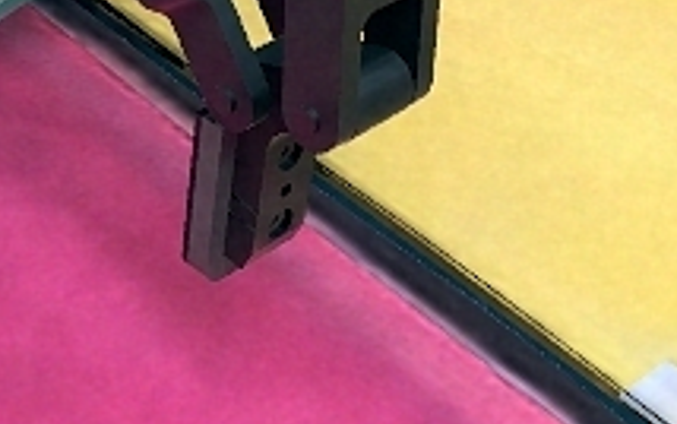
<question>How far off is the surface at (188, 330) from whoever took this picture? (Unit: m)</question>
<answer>Around 0.319 metres.</answer>
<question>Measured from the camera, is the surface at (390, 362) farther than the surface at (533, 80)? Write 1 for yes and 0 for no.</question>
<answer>0</answer>
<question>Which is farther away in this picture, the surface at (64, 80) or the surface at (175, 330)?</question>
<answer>The surface at (64, 80).</answer>
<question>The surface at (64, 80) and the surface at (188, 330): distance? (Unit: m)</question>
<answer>Around 0.092 metres.</answer>
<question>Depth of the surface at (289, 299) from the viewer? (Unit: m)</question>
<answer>Around 0.331 metres.</answer>
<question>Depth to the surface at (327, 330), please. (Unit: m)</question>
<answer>Around 0.325 metres.</answer>
